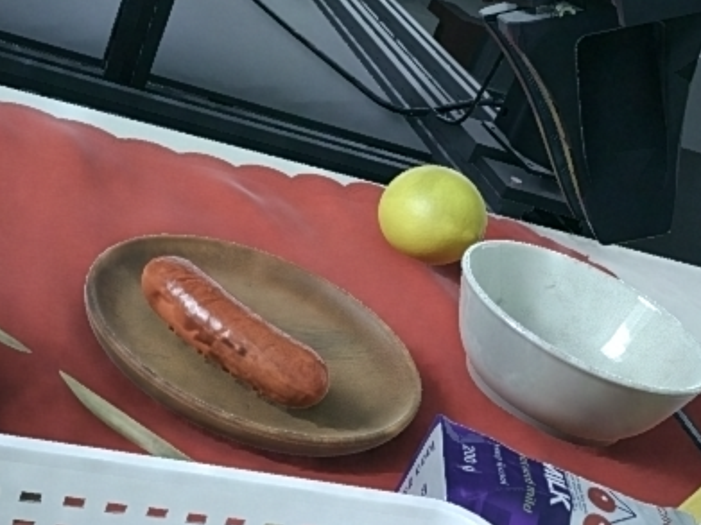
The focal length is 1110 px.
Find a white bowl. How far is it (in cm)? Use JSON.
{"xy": [545, 361], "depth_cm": 48.3}
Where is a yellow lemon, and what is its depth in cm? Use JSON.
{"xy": [422, 226], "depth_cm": 61.4}
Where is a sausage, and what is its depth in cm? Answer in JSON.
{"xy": [205, 312], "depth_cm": 43.9}
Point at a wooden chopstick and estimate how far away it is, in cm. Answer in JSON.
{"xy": [140, 436], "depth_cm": 38.9}
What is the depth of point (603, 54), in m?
0.307
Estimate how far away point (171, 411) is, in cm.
41.9
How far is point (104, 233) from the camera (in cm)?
52.3
